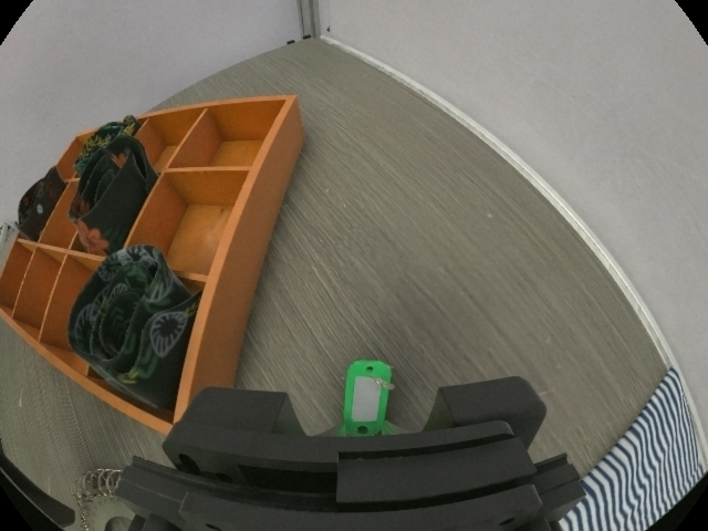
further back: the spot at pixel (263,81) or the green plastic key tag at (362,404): spot at pixel (263,81)
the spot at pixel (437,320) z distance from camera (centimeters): 18.2
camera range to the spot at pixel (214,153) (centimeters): 24.4
